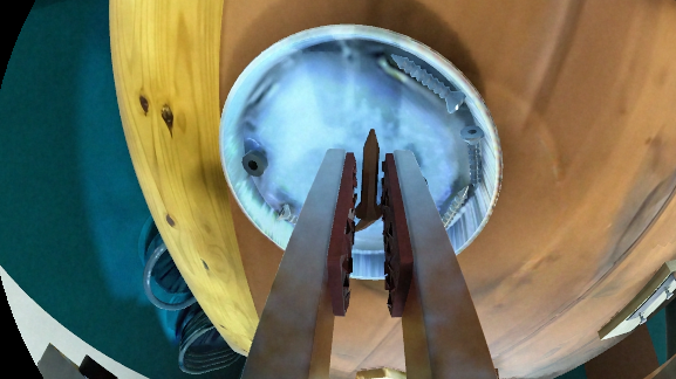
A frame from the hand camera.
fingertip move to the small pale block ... 0.002 m to the left / 0.278 m down / 0.032 m forward.
